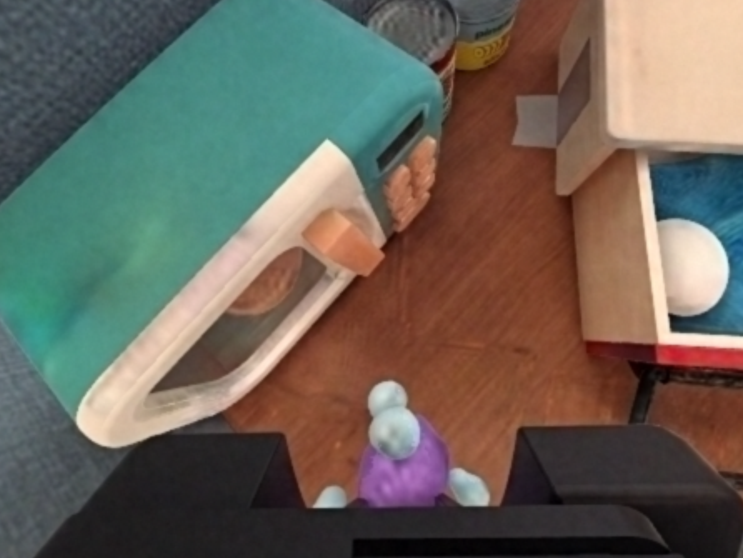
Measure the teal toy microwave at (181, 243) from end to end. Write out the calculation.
Actual span ≈ 19.0 cm
Opposite edges: (41, 377), (392, 43)
Span in the image = √((392 − 41)² + (377 − 43)²) = 485 px
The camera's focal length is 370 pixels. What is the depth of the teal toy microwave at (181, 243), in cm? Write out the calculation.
Depth = focal length × actual span ÷ span in the image = 370 × 19.0 ÷ 485 = 14.5 cm
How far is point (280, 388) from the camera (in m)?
0.274
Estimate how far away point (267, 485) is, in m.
0.043
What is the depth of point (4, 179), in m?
0.172
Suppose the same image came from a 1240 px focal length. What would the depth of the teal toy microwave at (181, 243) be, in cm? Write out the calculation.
Depth = focal length × actual span ÷ span in the image = 1240 × 19.0 ÷ 485 = 48.6 cm
